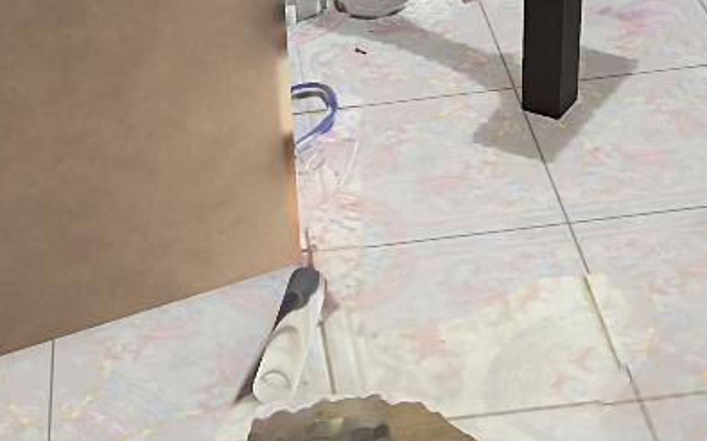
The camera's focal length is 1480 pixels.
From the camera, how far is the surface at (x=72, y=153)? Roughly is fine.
I'd estimate 146 centimetres.
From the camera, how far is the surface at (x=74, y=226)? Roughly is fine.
I'd estimate 151 centimetres.
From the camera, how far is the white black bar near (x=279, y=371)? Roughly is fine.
I'd estimate 147 centimetres.
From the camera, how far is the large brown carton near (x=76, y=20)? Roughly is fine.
I'd estimate 138 centimetres.
